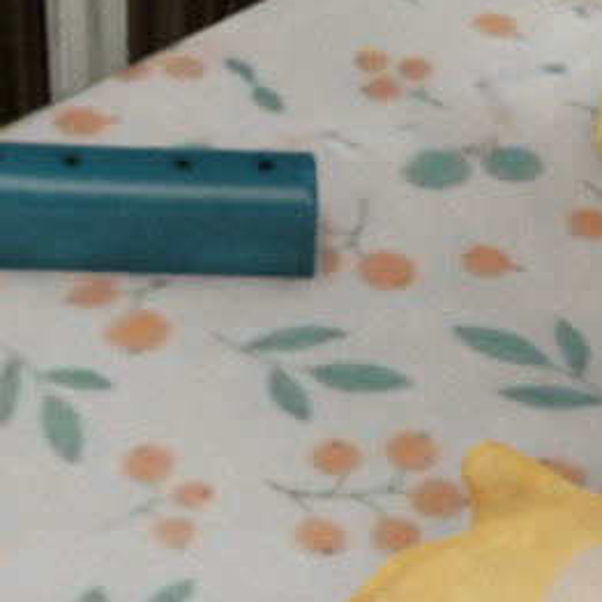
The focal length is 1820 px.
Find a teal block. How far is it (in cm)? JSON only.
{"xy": [88, 197], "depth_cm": 80.9}
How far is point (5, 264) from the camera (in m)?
0.82
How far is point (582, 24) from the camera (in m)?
1.01
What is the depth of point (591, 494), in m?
0.62
